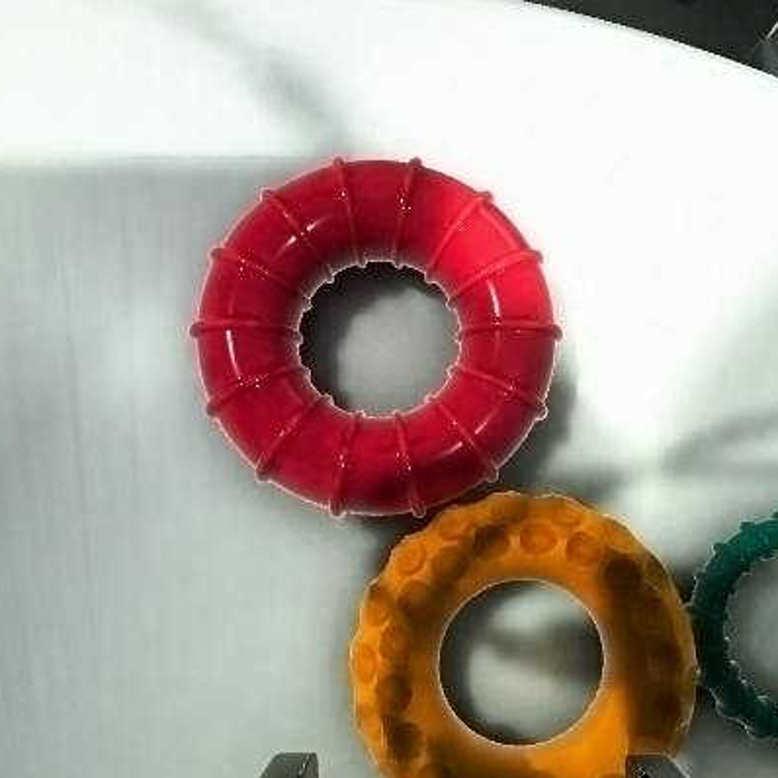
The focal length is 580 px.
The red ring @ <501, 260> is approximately 9 cm in width.
